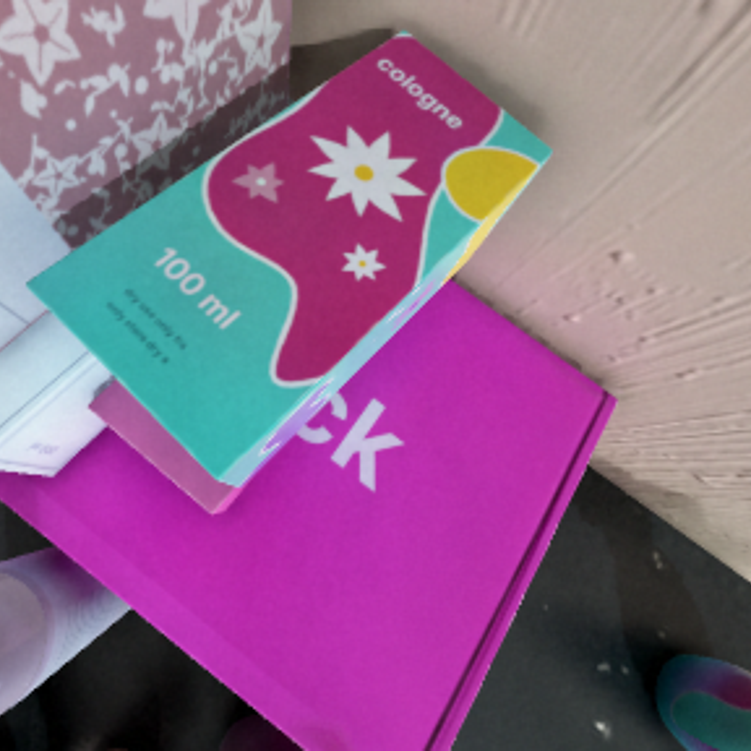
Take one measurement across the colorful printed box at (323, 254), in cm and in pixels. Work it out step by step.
Real size ~ 7.2 cm
Endpoints: (220, 151), (398, 329)
Size in pixels = sqrt((398 - 220)**2 + (329 - 151)**2) = 252 px
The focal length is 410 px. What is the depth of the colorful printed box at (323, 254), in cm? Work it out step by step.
Depth = focal length * real size / size in pixels = 410 * 7.2 / 252 = 11.7 cm
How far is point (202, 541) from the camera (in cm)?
17.5
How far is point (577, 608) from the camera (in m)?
0.293
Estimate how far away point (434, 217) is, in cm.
11.6
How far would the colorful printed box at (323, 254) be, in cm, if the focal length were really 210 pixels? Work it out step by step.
Depth = focal length * real size / size in pixels = 210 * 7.2 / 252 = 6.0 cm
